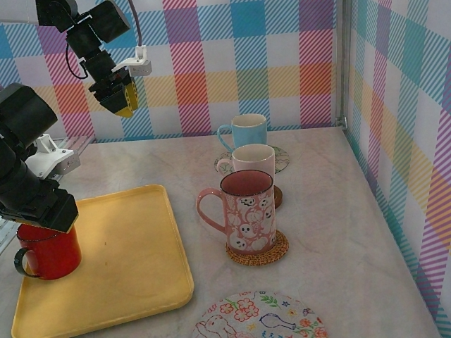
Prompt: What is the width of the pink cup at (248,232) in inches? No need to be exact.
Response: 5 in

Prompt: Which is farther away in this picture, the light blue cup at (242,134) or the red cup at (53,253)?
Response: the light blue cup

